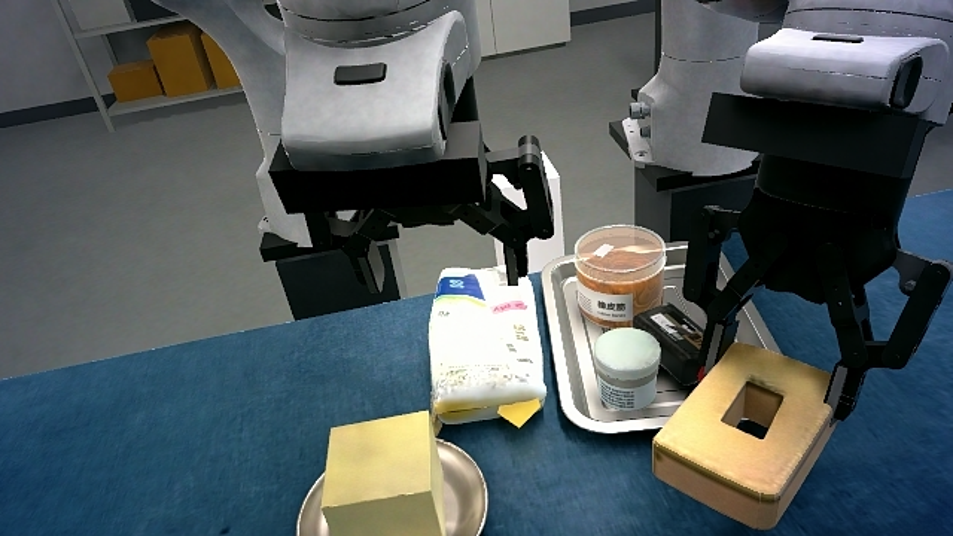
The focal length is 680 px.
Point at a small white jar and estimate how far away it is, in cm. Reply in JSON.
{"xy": [620, 390], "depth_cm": 53.9}
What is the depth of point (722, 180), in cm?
86.4
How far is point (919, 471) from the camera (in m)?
0.474
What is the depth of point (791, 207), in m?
0.381
